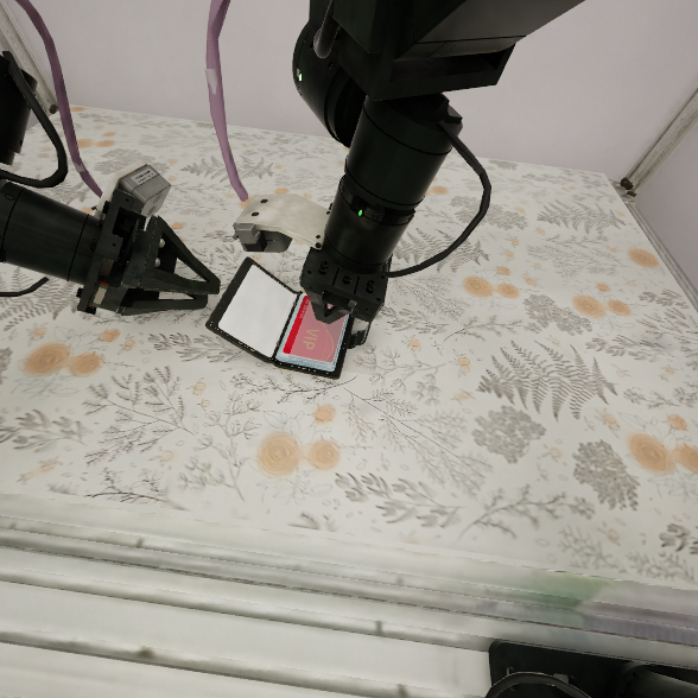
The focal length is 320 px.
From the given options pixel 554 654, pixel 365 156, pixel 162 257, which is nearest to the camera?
pixel 365 156

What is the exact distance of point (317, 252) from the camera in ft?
0.813

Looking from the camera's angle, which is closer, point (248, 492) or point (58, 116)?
point (248, 492)

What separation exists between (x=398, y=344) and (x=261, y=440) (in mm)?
180

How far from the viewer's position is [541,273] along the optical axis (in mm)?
459

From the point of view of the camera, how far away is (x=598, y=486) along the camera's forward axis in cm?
29.1

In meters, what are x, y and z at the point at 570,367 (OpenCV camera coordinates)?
(0.253, 0.023, 0.366)

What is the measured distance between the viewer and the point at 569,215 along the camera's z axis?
555 mm

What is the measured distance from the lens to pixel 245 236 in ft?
0.785

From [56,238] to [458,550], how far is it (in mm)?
384

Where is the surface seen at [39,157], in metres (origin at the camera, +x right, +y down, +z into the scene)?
(-0.523, -0.322, 0.543)

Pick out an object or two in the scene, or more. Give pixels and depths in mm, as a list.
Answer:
- card holder (252, 300): 346 mm

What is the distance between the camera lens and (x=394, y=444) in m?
0.299

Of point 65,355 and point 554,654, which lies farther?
point 65,355

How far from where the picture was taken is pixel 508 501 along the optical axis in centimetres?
27.7

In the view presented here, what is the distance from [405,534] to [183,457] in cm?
20.0

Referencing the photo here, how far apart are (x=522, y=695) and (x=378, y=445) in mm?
181

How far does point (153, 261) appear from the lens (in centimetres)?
26.0
